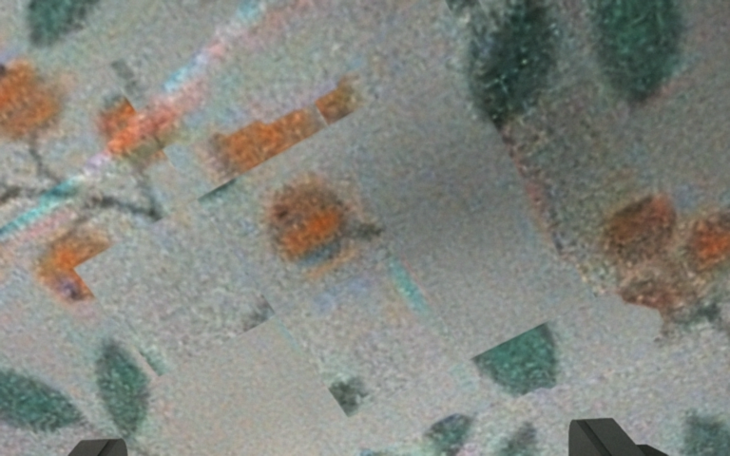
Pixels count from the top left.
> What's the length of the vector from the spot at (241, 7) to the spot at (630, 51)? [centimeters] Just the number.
10
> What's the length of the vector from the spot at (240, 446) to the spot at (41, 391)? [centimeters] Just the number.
6
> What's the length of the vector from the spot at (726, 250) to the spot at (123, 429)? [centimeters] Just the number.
18
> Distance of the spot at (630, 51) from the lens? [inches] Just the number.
8
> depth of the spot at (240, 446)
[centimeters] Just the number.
24
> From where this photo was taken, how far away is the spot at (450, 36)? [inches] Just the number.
8
